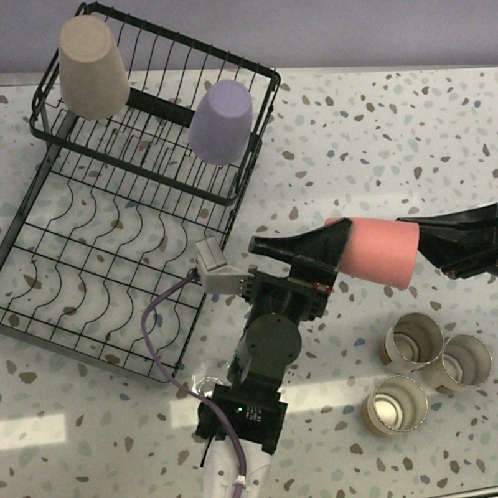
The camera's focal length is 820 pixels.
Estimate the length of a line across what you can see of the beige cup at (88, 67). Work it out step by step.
Physical span: about 8.0 cm
Edges: (59, 77), (120, 57)
Span in the image = sqrt((120 - 59)^2 + (77 - 57)^2) = 64 px
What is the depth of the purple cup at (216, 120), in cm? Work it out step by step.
Physical span: about 7.2 cm
Edges: (194, 115), (250, 129)
Span in the image = sqrt((250 - 194)^2 + (129 - 115)^2) = 58 px
Distance = focal length * physical span / span in the image = 820 * 7.2 / 58 = 101.8 cm
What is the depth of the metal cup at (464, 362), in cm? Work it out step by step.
Physical span: about 10.3 cm
Edges: (436, 391), (484, 343)
Span in the image = sqrt((484 - 436)^2 + (391 - 343)^2) = 68 px
Distance = focal length * physical span / span in the image = 820 * 10.3 / 68 = 124.2 cm
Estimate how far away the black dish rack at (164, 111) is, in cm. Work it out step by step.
Physical span: about 29.4 cm
Edges: (40, 164), (230, 232)
Span in the image = sqrt((230 - 40)^2 + (232 - 164)^2) = 202 px
Distance = focal length * physical span / span in the image = 820 * 29.4 / 202 = 119.3 cm
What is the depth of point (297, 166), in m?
1.319
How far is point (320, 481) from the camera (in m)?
1.140
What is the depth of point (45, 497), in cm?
106.1
